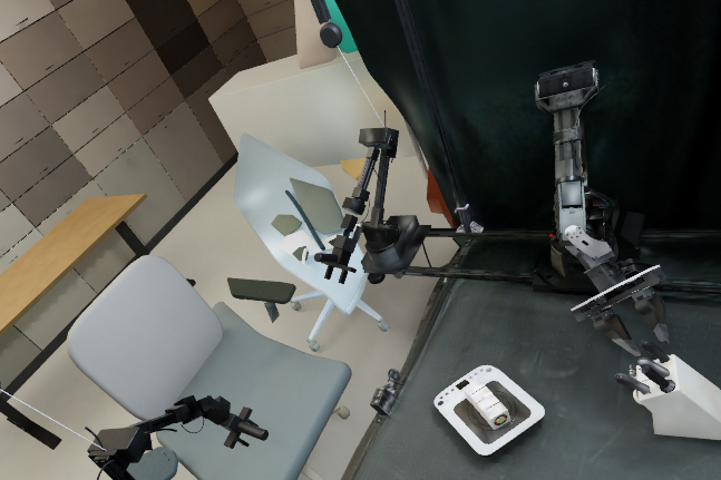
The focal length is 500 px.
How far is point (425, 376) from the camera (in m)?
1.173
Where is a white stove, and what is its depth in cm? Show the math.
Pixel: (493, 378)
Edge pixels: (460, 435), (516, 384)
Apparent size = √((516 - 460)² + (435 - 384)²) = 76 px
Real size ≈ 15.8 cm
Distance from the camera = focal length · real size / apparent size = 500 · 15.8 / 76 = 103.9 cm
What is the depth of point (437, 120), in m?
1.239
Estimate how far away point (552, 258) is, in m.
1.171
